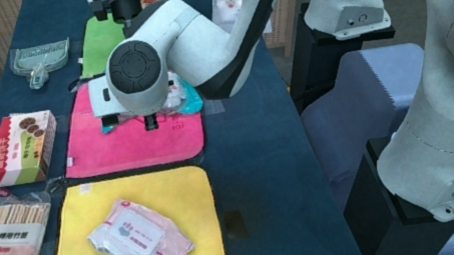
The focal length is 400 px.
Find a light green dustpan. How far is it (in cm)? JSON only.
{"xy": [36, 68], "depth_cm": 102.8}
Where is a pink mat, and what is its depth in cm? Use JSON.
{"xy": [169, 152], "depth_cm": 84.2}
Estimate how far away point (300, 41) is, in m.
1.197
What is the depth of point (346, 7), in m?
1.014
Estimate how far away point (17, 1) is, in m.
1.832
